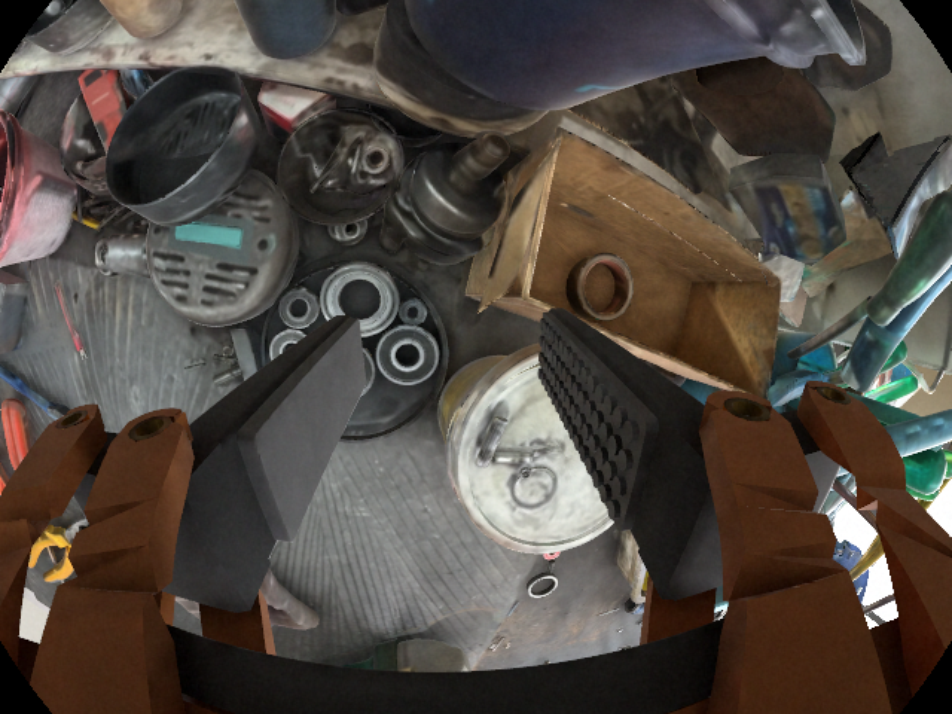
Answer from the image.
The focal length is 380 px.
In this picture, the round slotted motor cover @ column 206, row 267 is left of the gripper or right? Tell me briefly. From what I can see, left.
Is the gripper's aim off the dark grey machine component by no more than 1.8 cm? No.
on the wrist cam picture how far up or down is the round slotted motor cover from where the fingers aim
Measure in cm. Roughly is fine. Tell me briefly. 2 cm up relative to the gripper axis.
Please report the left/right offset of the black round bowl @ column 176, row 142 from the gripper. Measure in cm. Roughly is fine. Tell me briefly. Looks like 18 cm to the left.
Relative to my fingertips, how far to the side is pixel column 161, row 170, in cm? Roughly is fine. Tell me briefly. Around 18 cm to the left.
